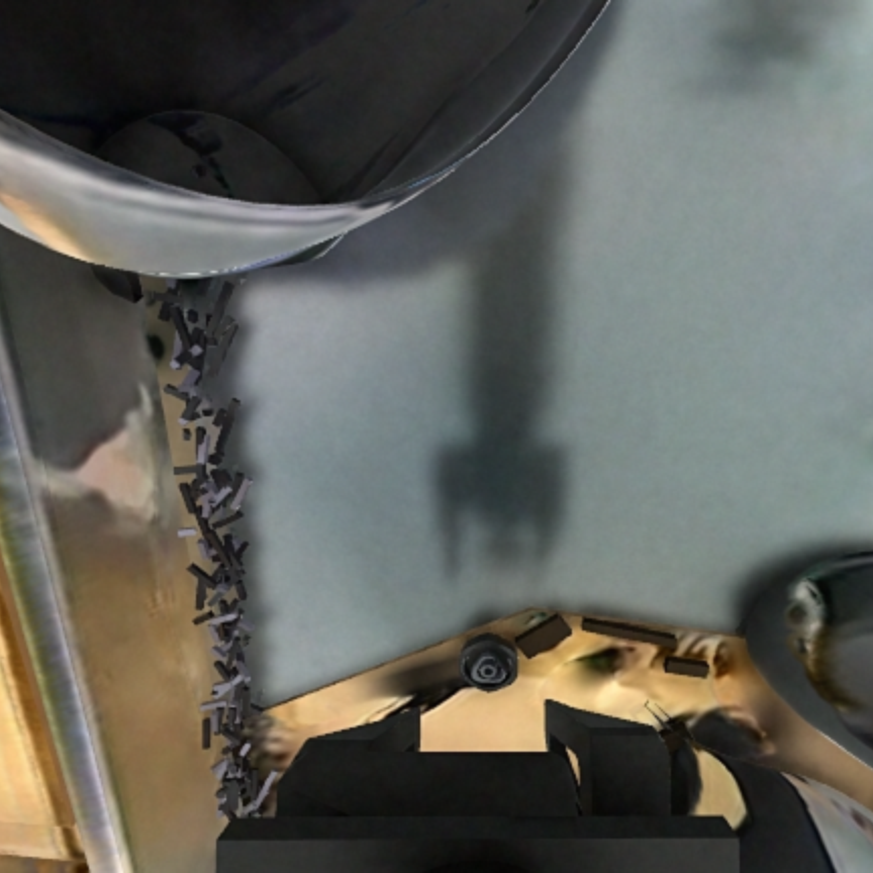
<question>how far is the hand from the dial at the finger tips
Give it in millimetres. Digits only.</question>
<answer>37</answer>
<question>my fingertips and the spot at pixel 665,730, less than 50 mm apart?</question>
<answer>no</answer>
